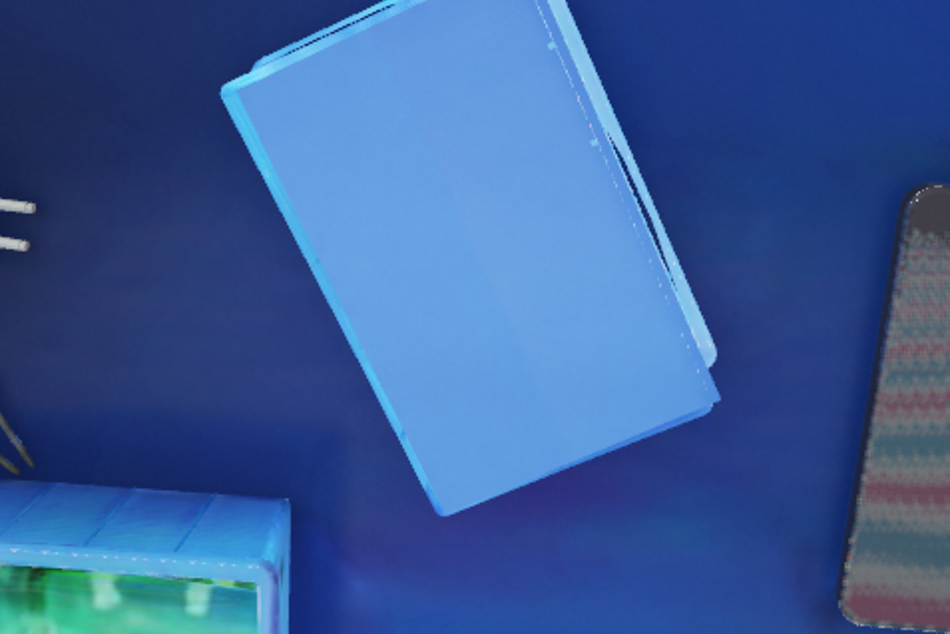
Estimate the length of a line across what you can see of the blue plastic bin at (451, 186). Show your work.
Physical span ~ 13.7 cm
Opposite edges: (374, 6), (586, 460)
Apparent span = sqrt((586 - 374)**2 + (460 - 6)**2) = 501 px
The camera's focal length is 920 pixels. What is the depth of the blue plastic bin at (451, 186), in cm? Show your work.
Depth = focal length * physical span / apparent span = 920 * 13.7 / 501 = 25.2 cm
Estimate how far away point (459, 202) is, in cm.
24.5
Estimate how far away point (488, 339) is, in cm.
25.2
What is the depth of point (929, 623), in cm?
30.5
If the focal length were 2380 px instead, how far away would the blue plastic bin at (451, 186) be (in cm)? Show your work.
Depth = focal length * physical span / apparent span = 2380 * 13.7 / 501 = 65.1 cm
